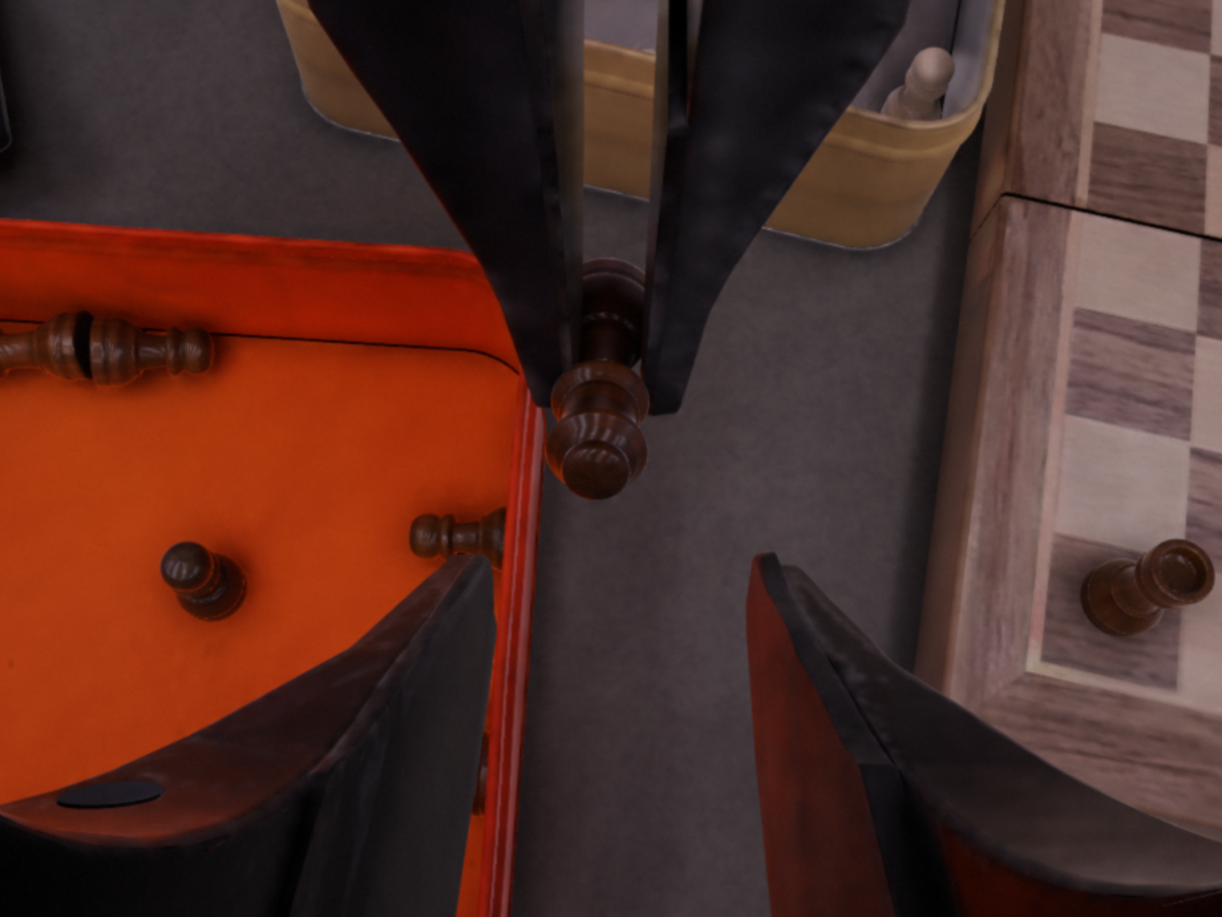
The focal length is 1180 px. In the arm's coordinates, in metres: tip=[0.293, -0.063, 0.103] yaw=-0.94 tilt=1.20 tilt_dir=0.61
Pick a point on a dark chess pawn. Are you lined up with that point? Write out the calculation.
Dark chess pawn: pixel (128, 359)
Spot straight below the gripper: (589, 700)
Gap right in the picture ≈ -0.116 m
Gap up in the picture ≈ 0.076 m
Picture right, in the arm's axes = (cos(yaw), sin(yaw)) = (cos(-0.94), sin(-0.94)) = (0.590, -0.808)
Picture up, in the arm's axes = (-sin(yaw), cos(yaw)) = (0.808, 0.590)
Move = gap right * picture right + gap up * picture up = -0.116 * (0.590, -0.808) + 0.076 * (0.808, 0.590) = (-0.007, 0.139) m
New position = tip + move = (0.293, -0.063) + (-0.007, 0.139) = (0.286, 0.076) m
Length of the move = sqrt((-0.007)^2 + 0.139^2) = 0.139 m
Lined up (within 0.02 m)? 0.139 >= 0.02, so no
